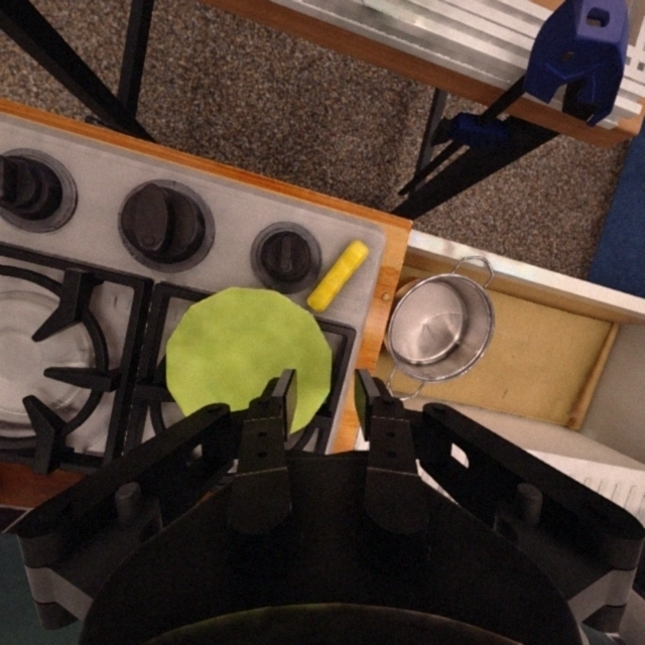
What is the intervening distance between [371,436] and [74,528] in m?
0.071

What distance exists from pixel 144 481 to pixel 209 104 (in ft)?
2.779

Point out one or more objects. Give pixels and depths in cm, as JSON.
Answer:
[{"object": "yellow stick-shaped block", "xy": [316, 303], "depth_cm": 18.1}, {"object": "stove knob", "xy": [174, 216], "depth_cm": 16.4}, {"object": "silver metal pot", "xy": [429, 339], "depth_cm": 26.3}]

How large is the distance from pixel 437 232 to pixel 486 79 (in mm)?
595

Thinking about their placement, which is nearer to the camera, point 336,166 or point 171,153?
point 171,153

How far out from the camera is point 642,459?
28.4cm

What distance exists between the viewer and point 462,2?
175mm

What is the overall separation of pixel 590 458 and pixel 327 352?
295mm

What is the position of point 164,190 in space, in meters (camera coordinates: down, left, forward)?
(-0.079, 0.095, 0.161)

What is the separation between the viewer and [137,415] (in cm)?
17.8

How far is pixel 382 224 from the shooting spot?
0.204 meters

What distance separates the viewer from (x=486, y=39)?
0.604 feet

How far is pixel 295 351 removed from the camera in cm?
16.9

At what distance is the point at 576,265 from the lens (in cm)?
81.4

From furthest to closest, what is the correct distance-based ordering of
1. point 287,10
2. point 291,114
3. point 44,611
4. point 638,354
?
point 291,114
point 638,354
point 287,10
point 44,611

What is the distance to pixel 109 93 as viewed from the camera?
44.1 cm

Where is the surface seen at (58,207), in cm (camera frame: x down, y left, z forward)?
(-7.1, 16.2, 16.5)

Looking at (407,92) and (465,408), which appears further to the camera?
(407,92)
